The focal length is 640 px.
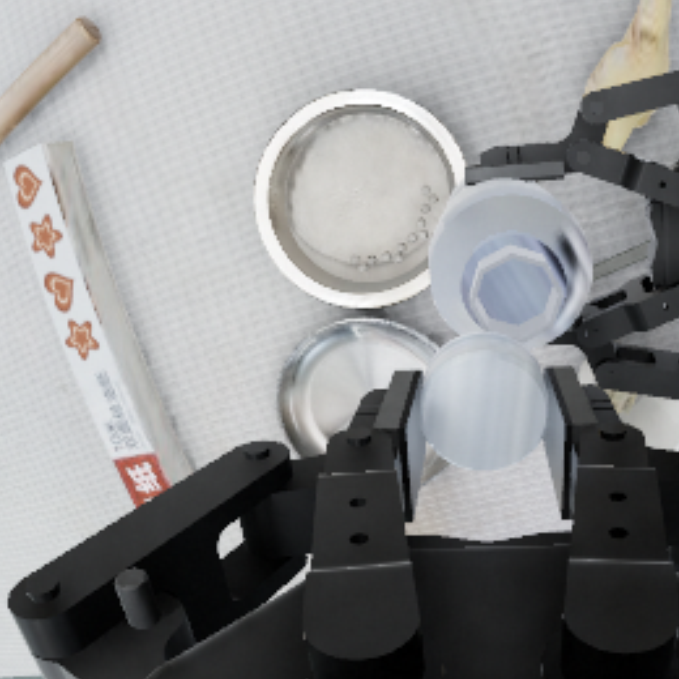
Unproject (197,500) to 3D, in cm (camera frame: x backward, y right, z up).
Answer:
(-10.2, -2.4, -2.6)

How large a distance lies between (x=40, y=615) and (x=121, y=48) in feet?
1.477

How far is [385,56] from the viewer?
1.298 ft

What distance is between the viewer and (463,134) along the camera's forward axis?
401 millimetres

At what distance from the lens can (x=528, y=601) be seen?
71 millimetres

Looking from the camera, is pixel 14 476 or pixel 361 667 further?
pixel 14 476

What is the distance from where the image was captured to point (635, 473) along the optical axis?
8.5 centimetres

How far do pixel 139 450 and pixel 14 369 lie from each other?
16.2 cm

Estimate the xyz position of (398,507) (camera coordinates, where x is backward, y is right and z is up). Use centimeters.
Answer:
(-8.5, 0.8, -2.3)

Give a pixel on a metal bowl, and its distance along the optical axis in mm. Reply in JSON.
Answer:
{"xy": [403, 108], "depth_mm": 368}

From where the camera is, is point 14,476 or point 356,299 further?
point 14,476

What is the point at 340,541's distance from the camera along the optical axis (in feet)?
0.260

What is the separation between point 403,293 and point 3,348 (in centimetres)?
37.1

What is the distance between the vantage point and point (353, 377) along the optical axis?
1.539 feet

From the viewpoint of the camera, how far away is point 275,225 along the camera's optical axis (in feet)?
1.345

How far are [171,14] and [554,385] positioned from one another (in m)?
0.407

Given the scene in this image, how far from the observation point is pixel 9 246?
50.0 centimetres

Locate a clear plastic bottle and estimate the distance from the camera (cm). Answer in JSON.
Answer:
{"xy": [489, 254], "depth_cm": 18.1}

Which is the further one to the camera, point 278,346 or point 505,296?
point 278,346
